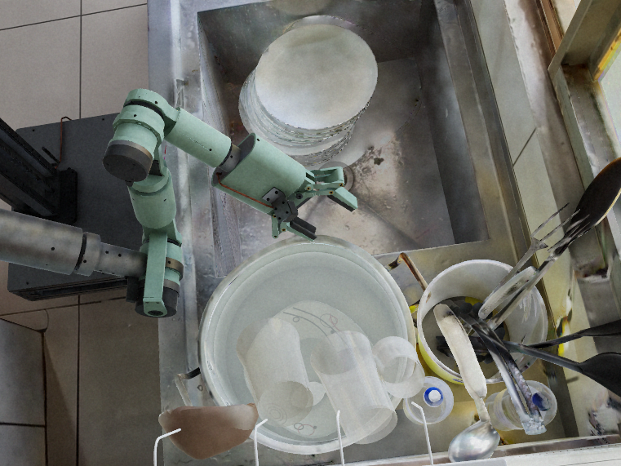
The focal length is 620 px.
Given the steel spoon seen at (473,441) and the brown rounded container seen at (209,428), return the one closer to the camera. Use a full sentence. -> Looking at the steel spoon seen at (473,441) and the brown rounded container seen at (209,428), the camera sits closer to the brown rounded container.
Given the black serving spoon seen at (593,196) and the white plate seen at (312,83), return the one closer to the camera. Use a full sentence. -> Looking at the black serving spoon seen at (593,196) and the white plate seen at (312,83), the camera sits closer to the black serving spoon.
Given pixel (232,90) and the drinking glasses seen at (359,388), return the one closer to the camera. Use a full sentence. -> Looking at pixel (232,90) and the drinking glasses seen at (359,388), the camera sits closer to the drinking glasses seen at (359,388).
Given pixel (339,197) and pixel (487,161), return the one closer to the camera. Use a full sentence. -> Looking at pixel (339,197) and pixel (487,161), the camera sits closer to pixel (339,197).
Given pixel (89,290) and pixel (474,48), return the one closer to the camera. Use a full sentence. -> Looking at pixel (89,290) and pixel (474,48), the camera sits closer to pixel (474,48).
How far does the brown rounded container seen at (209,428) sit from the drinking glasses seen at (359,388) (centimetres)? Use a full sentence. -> A straight line from the drinking glasses seen at (359,388) to the brown rounded container seen at (209,428) would be 16.0 cm long.
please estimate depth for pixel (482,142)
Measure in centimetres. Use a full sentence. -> In this image, the depth of pixel (482,142) is roughly 118.5 cm.
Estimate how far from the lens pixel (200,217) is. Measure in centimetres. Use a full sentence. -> The camera is separated from pixel (200,217) by 118.6 cm.
